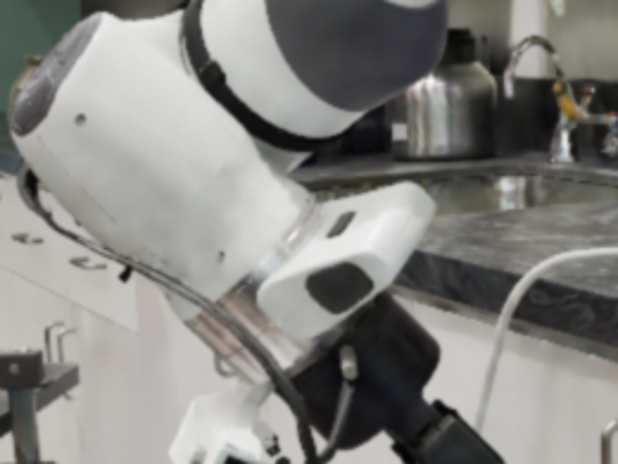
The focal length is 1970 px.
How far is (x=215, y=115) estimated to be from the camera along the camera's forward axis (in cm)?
93.1

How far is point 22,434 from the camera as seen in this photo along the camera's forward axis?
1.470 m

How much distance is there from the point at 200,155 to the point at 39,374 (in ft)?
1.896

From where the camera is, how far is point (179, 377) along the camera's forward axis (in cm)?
249.3

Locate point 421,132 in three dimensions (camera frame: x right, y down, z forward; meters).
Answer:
(0.153, -0.136, 2.678)

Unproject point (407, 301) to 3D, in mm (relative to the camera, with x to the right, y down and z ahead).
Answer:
(88, 62, 1764)

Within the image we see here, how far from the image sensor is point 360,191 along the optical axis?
2.518 metres

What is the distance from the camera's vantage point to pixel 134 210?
35.99 inches

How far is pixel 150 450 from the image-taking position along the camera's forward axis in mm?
2658

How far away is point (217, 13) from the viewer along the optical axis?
3.153 ft

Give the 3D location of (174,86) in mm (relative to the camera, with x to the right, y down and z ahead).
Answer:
(-62, -67, 924)

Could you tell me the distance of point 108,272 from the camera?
9.156ft

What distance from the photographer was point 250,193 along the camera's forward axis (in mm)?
926
